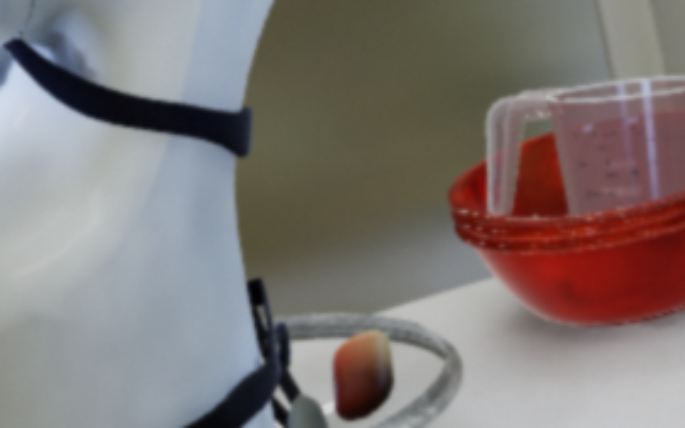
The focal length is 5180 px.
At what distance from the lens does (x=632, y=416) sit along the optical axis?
2393mm

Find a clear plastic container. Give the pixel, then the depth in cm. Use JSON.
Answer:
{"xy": [651, 121], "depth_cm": 250.0}

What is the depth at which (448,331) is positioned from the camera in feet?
8.475

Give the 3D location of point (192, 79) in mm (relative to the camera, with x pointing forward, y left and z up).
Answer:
(1457, 42, 38)

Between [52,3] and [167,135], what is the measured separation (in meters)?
0.049

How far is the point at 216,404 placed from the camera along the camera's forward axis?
147.9 centimetres

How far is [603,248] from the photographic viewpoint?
97.68 inches

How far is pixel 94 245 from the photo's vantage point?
4.762 ft

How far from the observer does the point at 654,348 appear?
2484 millimetres

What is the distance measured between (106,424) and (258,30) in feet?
0.404

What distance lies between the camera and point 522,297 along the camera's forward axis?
2.532 metres

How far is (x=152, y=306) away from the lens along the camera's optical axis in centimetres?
146.1

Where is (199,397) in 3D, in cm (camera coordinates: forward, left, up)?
(147.4, 4.1, -5.2)

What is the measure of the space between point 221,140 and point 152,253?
3.9cm
